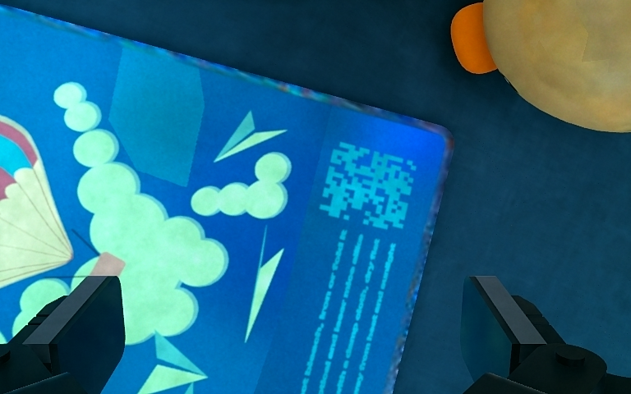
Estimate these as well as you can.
Can you tell me whether pixel column 536, row 331 or pixel column 522, row 60 is closer to the camera? Answer in a sentence.
Looking at pixel column 536, row 331 and pixel column 522, row 60, the camera sits closer to pixel column 536, row 331.

From the camera, how far is pixel column 44, row 227? In metres, please. Tell me briefly.
The depth of pixel column 44, row 227 is 0.223 m.

How far are pixel column 536, row 331 and pixel column 522, row 60 from each other? In metres, please. Answer in a sentence.
Taking depth into account, pixel column 536, row 331 and pixel column 522, row 60 are 0.113 m apart.

